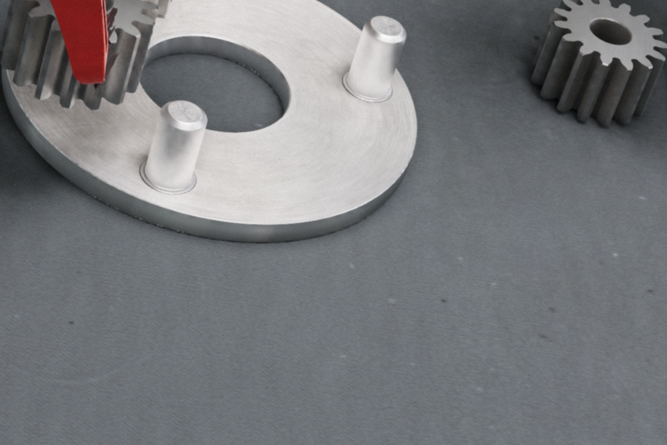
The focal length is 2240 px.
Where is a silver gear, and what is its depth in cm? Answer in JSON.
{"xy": [594, 77], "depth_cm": 76.7}
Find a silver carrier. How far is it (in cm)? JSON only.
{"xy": [142, 155], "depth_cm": 69.2}
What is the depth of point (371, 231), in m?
0.703
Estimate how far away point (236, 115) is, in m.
0.733
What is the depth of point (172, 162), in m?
0.675
